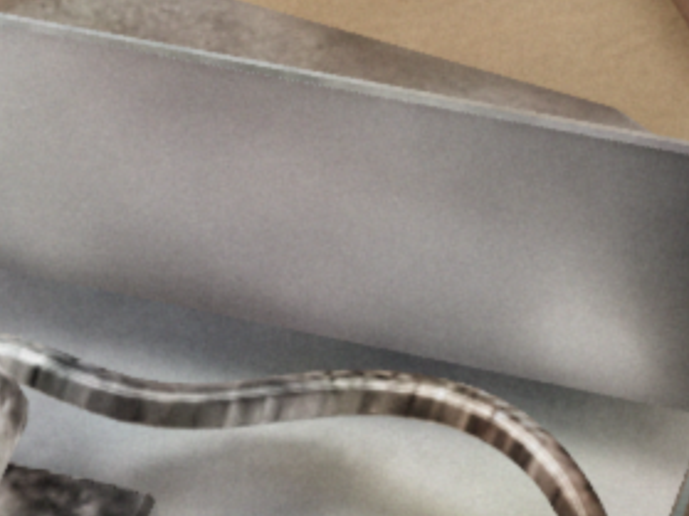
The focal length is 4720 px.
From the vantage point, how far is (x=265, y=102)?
0.558m

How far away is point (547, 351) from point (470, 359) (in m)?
0.012

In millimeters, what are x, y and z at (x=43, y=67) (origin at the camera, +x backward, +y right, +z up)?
(-568, -36, 23)

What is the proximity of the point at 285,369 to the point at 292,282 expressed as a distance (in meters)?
0.012

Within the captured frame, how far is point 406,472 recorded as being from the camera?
0.577 m

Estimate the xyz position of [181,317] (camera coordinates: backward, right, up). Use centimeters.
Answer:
(-59.7, -2.1, -0.8)

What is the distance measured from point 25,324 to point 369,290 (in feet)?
0.156

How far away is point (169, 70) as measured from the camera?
559 millimetres

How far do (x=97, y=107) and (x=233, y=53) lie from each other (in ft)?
0.192

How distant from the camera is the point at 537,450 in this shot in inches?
21.63

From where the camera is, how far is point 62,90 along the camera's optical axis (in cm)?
57.0

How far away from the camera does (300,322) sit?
0.591 metres

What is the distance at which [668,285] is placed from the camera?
1.831 feet

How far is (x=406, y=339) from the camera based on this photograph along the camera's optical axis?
1.923 ft

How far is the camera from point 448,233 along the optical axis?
565 millimetres

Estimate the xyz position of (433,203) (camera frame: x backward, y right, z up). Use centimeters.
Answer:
(-56.2, 1.1, 0.6)
